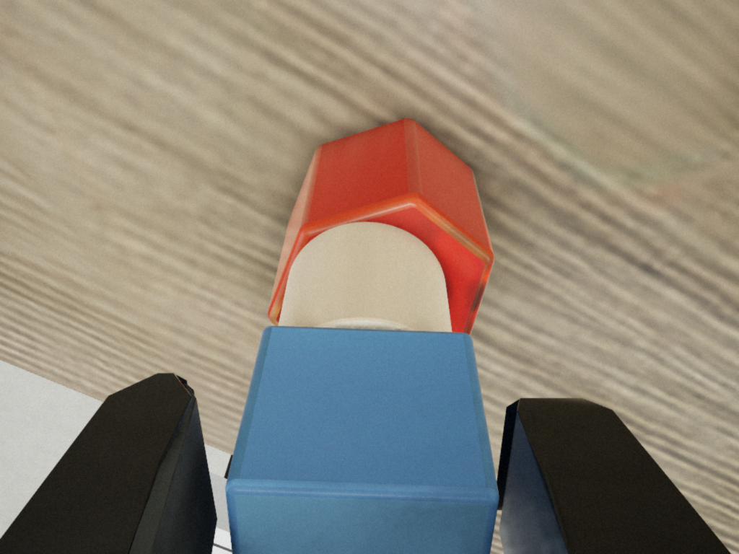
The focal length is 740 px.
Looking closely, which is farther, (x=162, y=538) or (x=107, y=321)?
(x=107, y=321)

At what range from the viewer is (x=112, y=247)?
0.179 metres

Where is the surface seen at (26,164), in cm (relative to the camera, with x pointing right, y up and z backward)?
(-7.7, 2.5, -16.7)

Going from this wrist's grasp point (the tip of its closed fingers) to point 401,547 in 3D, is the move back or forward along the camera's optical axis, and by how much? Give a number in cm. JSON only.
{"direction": "back", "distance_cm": 1.9}

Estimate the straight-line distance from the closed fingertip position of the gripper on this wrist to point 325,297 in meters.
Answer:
0.022

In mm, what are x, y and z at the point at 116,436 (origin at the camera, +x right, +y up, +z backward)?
(-29, -18, -84)

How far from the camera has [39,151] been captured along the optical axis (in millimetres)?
166

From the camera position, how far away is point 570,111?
0.159m

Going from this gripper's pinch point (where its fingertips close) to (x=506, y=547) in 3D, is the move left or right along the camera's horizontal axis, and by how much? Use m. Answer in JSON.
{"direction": "right", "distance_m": 0.020}

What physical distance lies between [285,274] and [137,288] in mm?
65

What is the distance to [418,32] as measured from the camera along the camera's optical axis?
151 millimetres

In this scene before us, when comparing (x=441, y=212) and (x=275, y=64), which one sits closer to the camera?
(x=441, y=212)

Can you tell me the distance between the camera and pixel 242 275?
0.182 meters

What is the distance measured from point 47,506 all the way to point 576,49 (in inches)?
5.04

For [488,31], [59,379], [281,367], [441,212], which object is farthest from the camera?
[59,379]

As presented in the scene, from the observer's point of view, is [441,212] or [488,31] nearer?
[441,212]

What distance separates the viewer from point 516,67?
0.154 m

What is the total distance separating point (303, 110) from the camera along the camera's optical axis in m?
0.160

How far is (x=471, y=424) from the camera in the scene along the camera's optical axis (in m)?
0.087

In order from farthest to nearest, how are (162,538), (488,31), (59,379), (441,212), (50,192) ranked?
1. (59,379)
2. (50,192)
3. (488,31)
4. (441,212)
5. (162,538)

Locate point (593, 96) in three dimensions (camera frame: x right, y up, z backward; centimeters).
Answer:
(4.7, 3.8, -15.7)

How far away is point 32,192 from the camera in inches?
6.74

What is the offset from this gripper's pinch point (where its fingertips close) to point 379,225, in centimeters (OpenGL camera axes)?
(0.3, 3.2, -2.5)

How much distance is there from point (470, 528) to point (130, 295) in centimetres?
12.9

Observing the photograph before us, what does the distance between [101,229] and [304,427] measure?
110 mm

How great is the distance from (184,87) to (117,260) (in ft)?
0.158

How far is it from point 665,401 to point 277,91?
0.131 m
